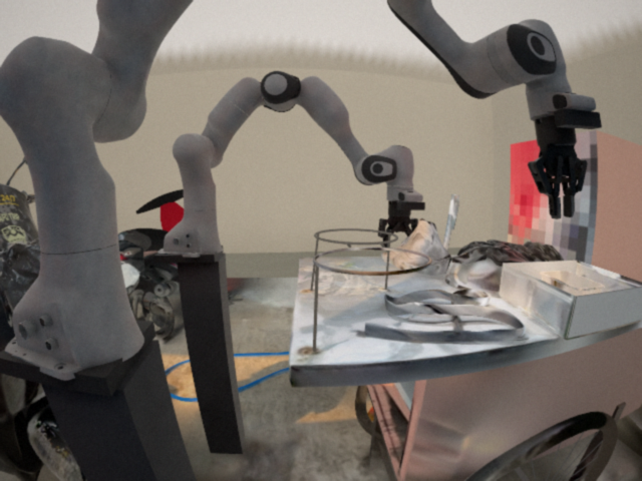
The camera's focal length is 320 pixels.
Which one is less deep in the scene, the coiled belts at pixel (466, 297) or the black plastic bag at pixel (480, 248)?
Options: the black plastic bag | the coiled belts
the coiled belts
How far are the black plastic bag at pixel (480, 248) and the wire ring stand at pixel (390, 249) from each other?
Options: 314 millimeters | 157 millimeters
314 millimeters
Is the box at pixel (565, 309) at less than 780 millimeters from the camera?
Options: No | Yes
Yes
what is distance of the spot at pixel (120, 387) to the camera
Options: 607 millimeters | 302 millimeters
302 millimeters
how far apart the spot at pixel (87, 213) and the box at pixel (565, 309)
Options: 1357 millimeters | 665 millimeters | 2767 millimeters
665 millimeters
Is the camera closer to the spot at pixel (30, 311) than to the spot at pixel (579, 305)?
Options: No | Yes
Yes
